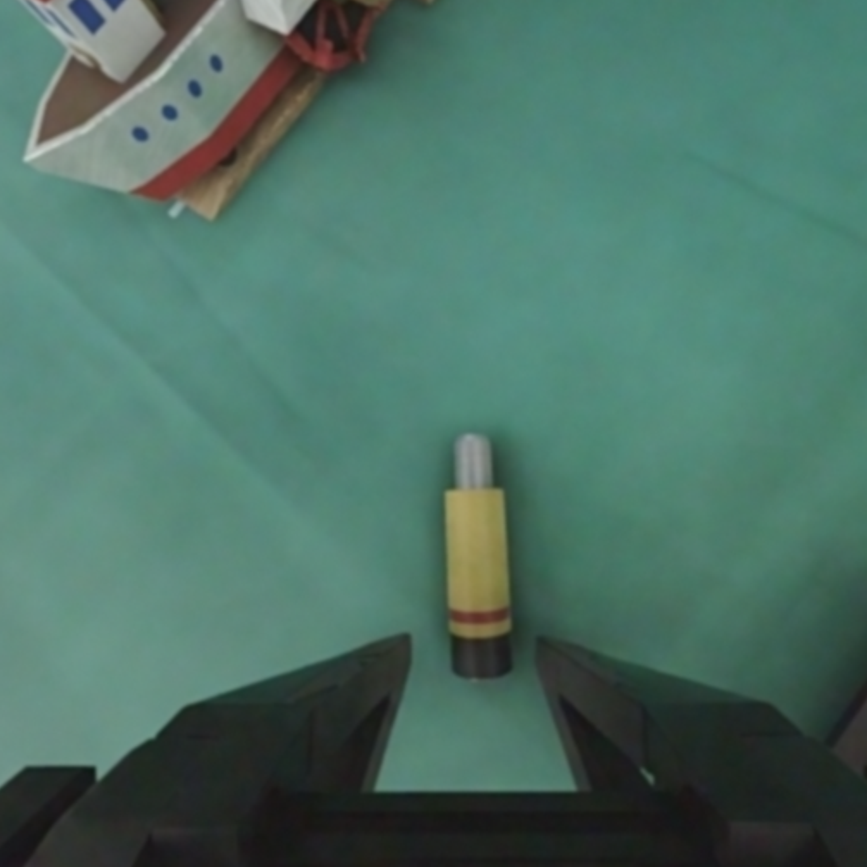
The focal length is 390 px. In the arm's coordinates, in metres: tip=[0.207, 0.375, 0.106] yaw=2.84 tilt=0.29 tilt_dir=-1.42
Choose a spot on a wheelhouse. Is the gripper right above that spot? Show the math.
Wheelhouse: pixel (88, 11)
Spot straight below the gripper: (476, 630)
Gap right in the image ≈ -0.135 m
Gap up in the image ≈ 0.224 m
Image right, in the arm's axes = (cos(yaw), sin(yaw)) = (cos(2.84), sin(2.84)) = (-0.955, 0.297)
Image up, in the arm's axes = (-sin(yaw), cos(yaw)) = (-0.297, -0.955)
Move = gap right × image right + gap up × image up = -0.135 × (-0.955, 0.297) + 0.224 × (-0.297, -0.955) = (0.062, -0.254) m
New position = tip + move = (0.207, 0.375) + (0.062, -0.254) = (0.269, 0.121) m
Length of the move = √(0.062² + (-0.254)²) = 0.261 m
Lined up (within 0.02 m)? 0.261 ≥ 0.02, so no
